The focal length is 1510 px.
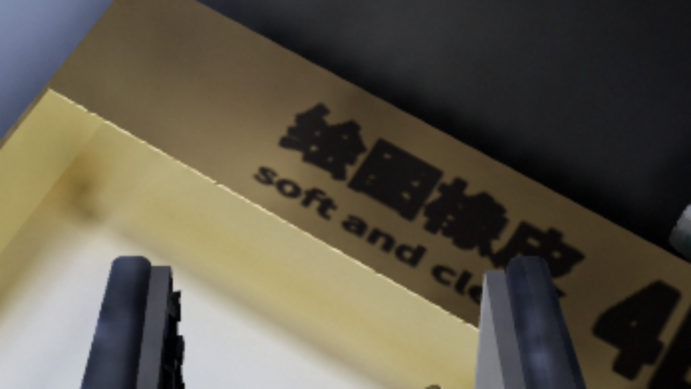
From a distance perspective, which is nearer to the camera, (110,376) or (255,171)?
(110,376)

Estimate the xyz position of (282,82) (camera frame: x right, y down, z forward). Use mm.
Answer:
(-9, -16, 220)

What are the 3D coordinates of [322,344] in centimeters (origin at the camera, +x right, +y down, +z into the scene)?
(-0.3, 2.2, 22.6)

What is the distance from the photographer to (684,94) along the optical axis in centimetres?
25.2

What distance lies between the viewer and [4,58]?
0.25m

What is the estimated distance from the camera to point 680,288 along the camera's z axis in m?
0.21

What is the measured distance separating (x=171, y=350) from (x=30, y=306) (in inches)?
3.34

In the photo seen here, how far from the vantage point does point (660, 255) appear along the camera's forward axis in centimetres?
21.0

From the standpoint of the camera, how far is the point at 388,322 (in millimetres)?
228

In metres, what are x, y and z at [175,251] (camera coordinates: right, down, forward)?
(-0.026, 0.009, 0.232)

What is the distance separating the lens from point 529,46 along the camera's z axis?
255 mm

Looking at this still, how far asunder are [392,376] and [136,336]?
85 mm

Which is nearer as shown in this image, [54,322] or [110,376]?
[110,376]

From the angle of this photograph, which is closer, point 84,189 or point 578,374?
point 578,374

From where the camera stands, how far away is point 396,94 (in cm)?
24.9

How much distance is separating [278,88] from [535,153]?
0.05 m

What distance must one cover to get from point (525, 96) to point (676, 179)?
1.09 inches

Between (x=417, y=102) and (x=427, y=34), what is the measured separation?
0.01 meters

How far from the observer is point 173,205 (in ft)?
0.77

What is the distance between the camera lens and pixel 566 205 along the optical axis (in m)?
0.21

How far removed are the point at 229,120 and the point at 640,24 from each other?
0.08 metres

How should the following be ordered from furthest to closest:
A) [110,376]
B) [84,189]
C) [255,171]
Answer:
[84,189] → [255,171] → [110,376]

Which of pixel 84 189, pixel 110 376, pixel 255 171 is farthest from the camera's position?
pixel 84 189
